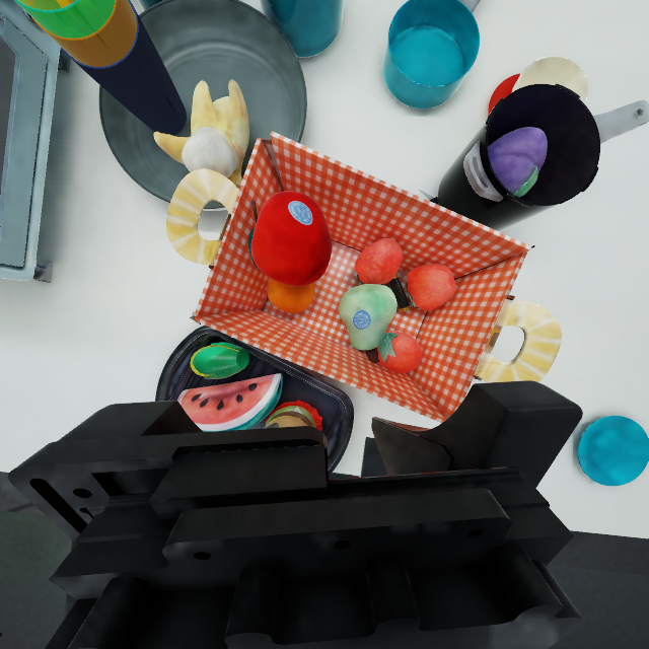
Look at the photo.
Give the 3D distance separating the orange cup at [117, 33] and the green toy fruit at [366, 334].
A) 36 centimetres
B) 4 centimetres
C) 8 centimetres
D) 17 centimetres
A)
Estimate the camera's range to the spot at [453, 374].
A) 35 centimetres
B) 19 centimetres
B)
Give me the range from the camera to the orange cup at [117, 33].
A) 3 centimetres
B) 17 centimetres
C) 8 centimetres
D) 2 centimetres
B)
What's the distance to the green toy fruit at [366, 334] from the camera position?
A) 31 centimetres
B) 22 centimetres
B)
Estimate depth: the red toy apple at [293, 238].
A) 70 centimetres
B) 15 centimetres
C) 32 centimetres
B)
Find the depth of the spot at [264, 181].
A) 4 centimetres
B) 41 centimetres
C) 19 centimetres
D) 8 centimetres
C)
